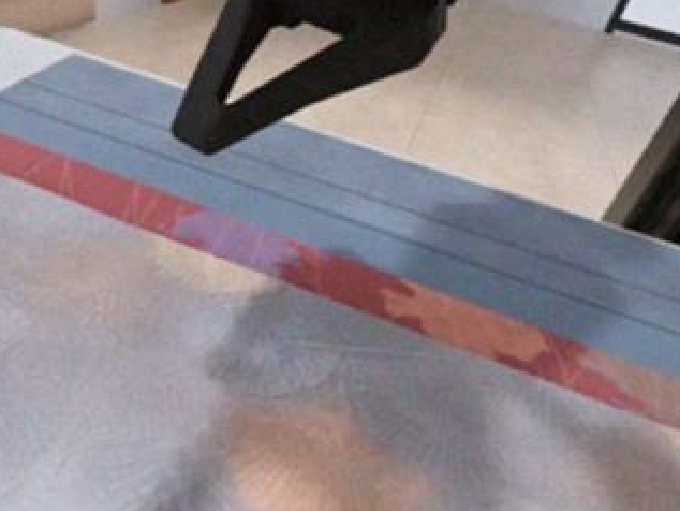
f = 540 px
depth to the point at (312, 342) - 0.192 m
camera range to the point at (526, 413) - 0.191 m
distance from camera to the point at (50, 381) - 0.155 m
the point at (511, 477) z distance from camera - 0.171 m
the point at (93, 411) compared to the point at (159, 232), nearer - the point at (93, 411)
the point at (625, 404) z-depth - 0.208 m
